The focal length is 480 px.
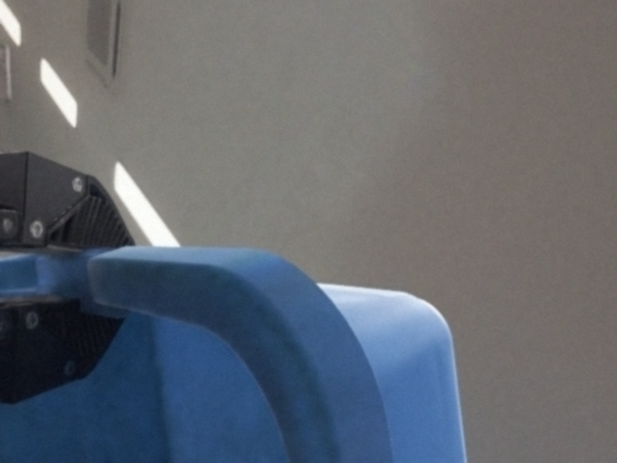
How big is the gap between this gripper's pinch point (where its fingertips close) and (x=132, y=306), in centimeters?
10.2

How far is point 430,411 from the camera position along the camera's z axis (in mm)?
112

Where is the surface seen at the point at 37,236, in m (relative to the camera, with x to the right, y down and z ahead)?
(-0.071, 0.001, 0.126)

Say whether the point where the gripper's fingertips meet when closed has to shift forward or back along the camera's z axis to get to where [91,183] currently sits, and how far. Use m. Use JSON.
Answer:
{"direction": "back", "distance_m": 0.034}

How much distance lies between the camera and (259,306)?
0.069 metres

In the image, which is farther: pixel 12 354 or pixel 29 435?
pixel 29 435

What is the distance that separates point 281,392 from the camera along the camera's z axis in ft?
0.225

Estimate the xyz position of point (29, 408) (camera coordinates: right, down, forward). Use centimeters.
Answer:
(-13.6, 8.6, 23.6)

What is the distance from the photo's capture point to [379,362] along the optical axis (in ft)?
0.317

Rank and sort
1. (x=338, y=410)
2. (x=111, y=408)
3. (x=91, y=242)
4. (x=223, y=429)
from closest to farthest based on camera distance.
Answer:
(x=338, y=410) < (x=91, y=242) < (x=223, y=429) < (x=111, y=408)

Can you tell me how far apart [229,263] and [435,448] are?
71 mm

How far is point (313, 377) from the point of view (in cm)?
6.5

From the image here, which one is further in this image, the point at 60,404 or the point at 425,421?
the point at 60,404

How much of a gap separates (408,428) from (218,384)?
14.2cm

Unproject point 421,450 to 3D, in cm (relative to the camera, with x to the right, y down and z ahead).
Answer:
(2.5, 4.8, 10.7)

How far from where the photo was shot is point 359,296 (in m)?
0.124

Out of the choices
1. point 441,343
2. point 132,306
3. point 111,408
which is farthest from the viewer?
point 111,408

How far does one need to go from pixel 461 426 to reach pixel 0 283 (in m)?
0.163

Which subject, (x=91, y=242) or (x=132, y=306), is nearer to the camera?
(x=132, y=306)

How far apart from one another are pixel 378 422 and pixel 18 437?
0.235 metres

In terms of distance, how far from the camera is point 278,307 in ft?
0.227

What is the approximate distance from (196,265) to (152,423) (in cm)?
22.5

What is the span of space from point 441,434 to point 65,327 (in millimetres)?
107

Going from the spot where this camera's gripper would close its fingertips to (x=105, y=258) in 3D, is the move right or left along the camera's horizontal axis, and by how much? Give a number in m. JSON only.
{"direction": "right", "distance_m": 0.036}

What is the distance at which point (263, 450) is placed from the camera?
8.15 inches

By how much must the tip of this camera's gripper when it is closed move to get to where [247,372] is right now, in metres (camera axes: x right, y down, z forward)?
(0.054, 0.044, 0.018)

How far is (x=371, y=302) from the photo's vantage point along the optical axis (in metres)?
0.118
